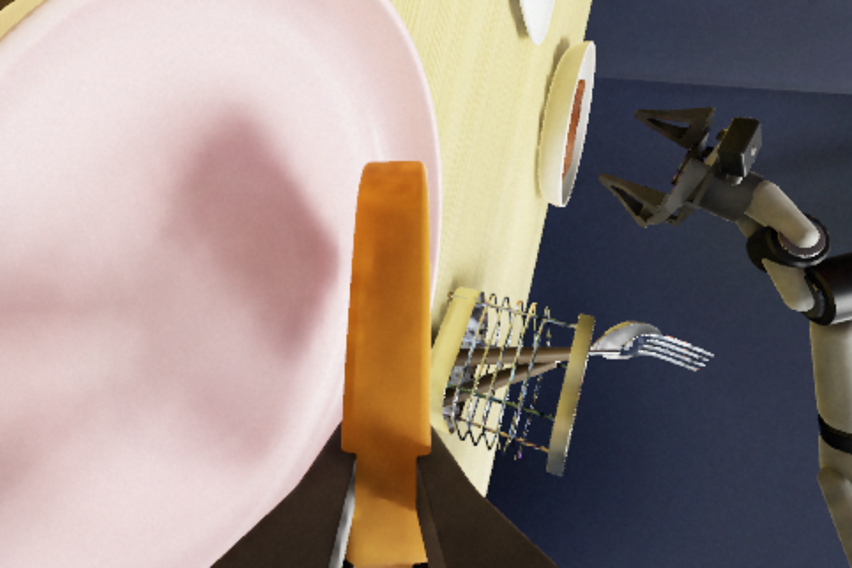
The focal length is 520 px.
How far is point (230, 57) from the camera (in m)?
0.14
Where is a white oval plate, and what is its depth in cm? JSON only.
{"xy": [552, 163], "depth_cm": 58.9}
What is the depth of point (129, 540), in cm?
13.7
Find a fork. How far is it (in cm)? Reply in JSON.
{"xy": [628, 349], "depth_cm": 38.7}
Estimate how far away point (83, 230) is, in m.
0.11
